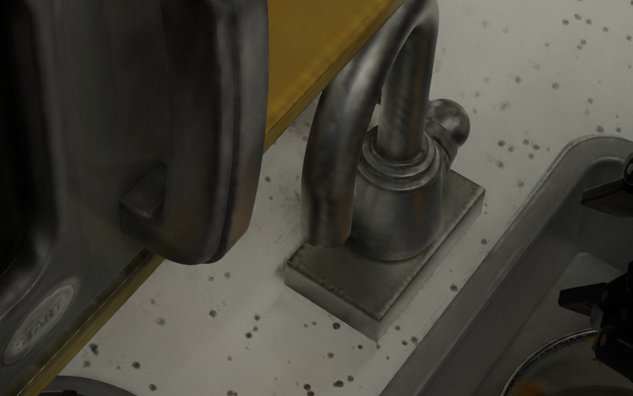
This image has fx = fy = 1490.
Who's closer to the camera, pixel <404, 320> or pixel <117, 306>?
A) pixel <117, 306>
B) pixel <404, 320>
A
How far away does pixel <214, 323> sit from the point where this was shot?
A) 0.41 m
B) 0.25 m
C) 0.66 m
D) 0.16 m
C
Estimate the camera's range to pixel <163, 357>.
A) 0.07 m
B) 0.15 m
C) 0.65 m
D) 0.31 m
C
what depth is pixel <226, 213> at
A) 0.22 m
B) 0.14 m
C) 0.33 m
D) 0.51 m
C
Estimate the camera's range to pixel <343, 376>.
A) 0.30 m
B) 0.65 m
B
Guess how far pixel <575, 27> is from the lens.
A) 0.78 m
B) 0.42 m
A
how far away is pixel <343, 376> from pixel <226, 213>
A) 0.11 m
B) 0.19 m
C) 0.32 m
C
